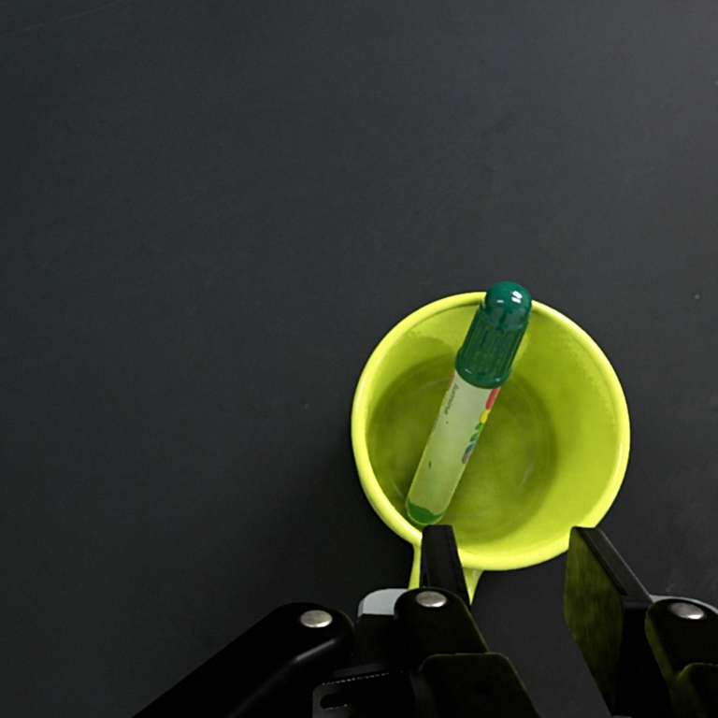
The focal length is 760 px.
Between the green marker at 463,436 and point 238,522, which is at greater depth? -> point 238,522
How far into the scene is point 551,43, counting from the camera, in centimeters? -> 36.7cm
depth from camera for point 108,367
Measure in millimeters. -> 336mm
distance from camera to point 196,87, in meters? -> 0.364m
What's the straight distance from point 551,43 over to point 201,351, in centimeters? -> 22.3cm
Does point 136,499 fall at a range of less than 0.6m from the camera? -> yes
